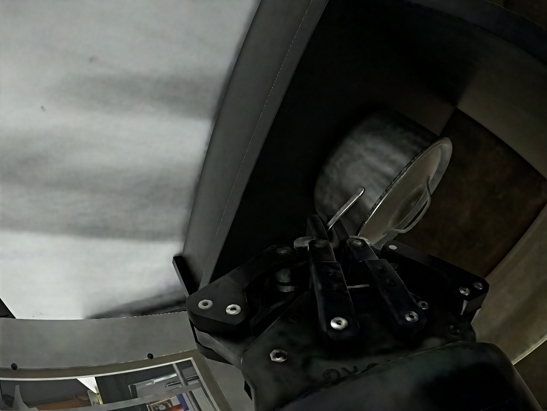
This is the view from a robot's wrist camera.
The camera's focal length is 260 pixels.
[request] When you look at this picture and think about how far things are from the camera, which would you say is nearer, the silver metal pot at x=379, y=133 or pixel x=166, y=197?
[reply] The silver metal pot at x=379, y=133.
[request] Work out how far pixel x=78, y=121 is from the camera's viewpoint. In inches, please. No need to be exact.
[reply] 5 inches.
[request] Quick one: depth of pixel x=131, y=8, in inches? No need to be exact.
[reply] 4 inches.
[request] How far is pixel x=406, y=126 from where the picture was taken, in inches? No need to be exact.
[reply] 6 inches.
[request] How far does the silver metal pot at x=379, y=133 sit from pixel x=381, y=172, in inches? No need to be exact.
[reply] 1 inch.
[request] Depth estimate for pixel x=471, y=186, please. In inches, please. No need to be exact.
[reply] 10 inches.
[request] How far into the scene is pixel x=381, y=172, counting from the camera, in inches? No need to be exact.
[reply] 6 inches.
